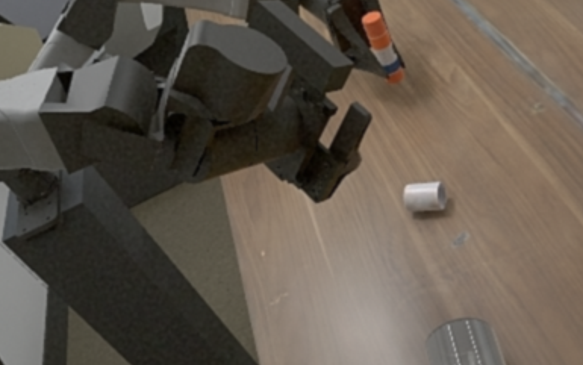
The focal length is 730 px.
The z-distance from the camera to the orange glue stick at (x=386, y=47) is 98.3 cm.
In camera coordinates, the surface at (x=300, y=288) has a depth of 87.8 cm.
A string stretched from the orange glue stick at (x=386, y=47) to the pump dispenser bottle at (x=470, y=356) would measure 49.0 cm.
